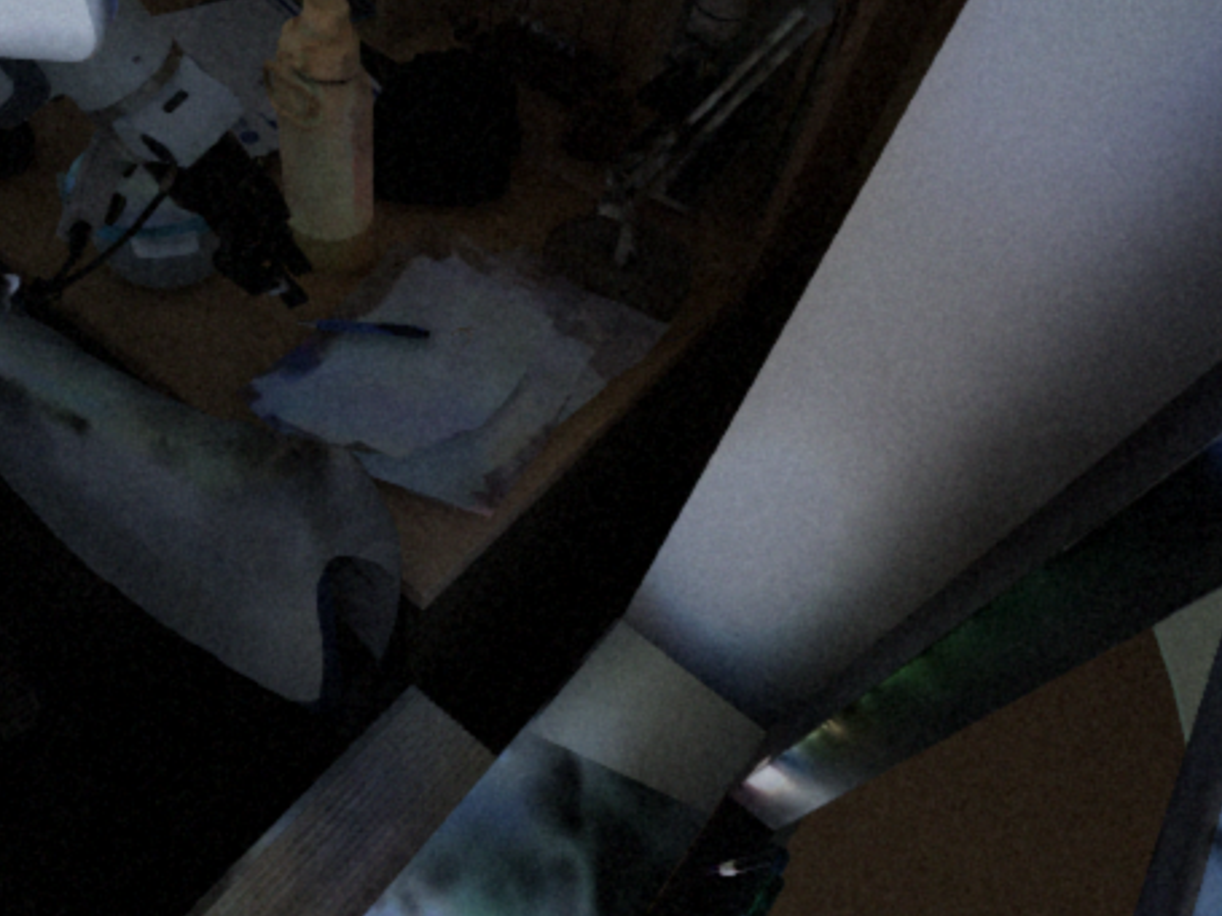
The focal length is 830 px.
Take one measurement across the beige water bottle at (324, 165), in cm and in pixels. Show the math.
Actual size ~ 20.3 cm
Opposite edges: (324, 81), (324, 273)
Size in pixels = 273 - 81 = 192 px
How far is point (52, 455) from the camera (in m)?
0.610
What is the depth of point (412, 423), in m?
0.779
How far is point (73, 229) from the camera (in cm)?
64.2
